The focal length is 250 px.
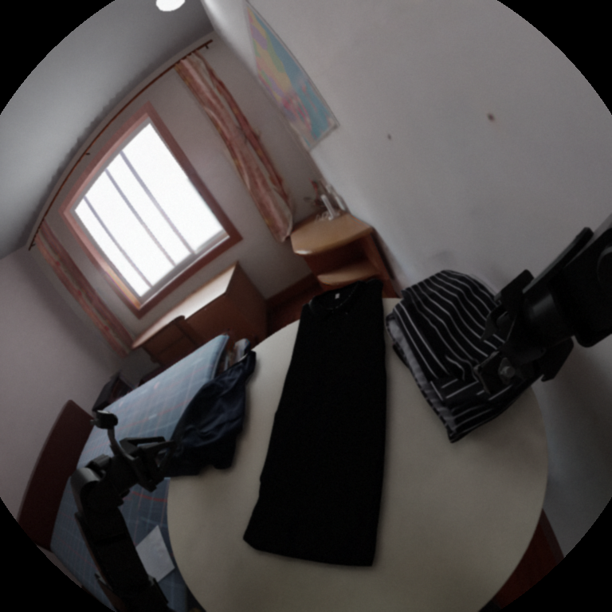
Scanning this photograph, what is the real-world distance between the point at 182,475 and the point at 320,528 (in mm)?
395

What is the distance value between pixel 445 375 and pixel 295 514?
31.5cm

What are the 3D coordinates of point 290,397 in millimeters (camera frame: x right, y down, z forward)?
(-33, 196, 509)

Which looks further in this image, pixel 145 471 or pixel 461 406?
pixel 145 471

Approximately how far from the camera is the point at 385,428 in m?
0.351

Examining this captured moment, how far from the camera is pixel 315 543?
245 millimetres

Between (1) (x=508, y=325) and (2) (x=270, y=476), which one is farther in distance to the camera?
(2) (x=270, y=476)

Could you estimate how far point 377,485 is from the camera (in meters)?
0.282

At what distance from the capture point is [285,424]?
457 mm

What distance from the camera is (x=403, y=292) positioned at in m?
0.490

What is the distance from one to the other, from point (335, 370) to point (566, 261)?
44.8 cm

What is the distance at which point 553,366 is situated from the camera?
14.4cm

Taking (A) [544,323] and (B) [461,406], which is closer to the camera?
(A) [544,323]

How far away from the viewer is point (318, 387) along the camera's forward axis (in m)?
0.490

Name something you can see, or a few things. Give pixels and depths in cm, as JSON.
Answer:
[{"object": "crumpled navy blue garment", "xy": [209, 429], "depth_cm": 51.5}, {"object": "black polo shirt", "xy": [327, 374], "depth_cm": 50.7}]

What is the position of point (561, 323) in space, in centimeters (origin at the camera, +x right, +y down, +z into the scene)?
(19.6, 1.3, 11.8)

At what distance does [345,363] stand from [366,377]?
0.211 feet

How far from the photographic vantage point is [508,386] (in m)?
0.233
